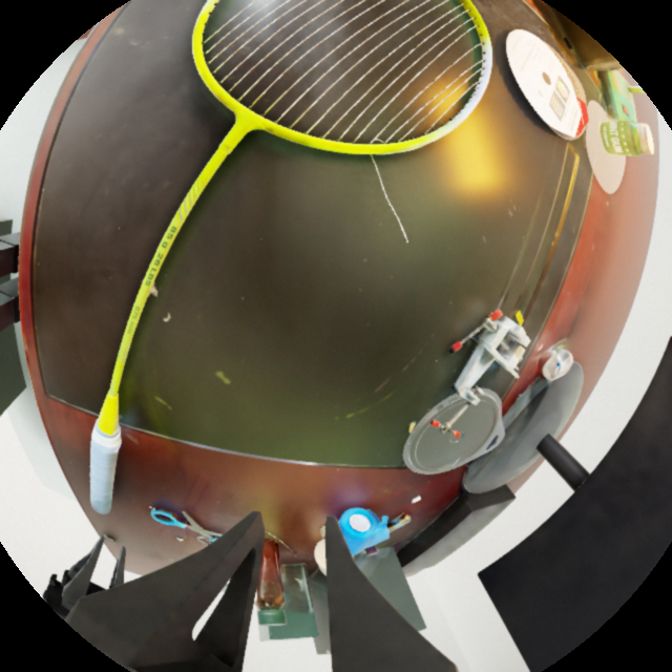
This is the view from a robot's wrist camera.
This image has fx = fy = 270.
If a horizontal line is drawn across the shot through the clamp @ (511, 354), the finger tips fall below it.
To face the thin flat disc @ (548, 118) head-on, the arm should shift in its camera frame up.
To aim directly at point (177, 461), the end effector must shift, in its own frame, down.
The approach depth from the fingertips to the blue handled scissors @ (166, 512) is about 12.4 cm.
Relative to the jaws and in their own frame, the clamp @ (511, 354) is 17.8 cm to the right, 3.5 cm up and 13.4 cm forward.
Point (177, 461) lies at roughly 21.3 cm from the camera.
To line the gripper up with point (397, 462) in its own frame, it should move 8.5 cm to the right and 9.8 cm down.
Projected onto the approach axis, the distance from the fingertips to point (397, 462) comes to 17.6 cm.
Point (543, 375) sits 31.6 cm from the gripper's fingertips.
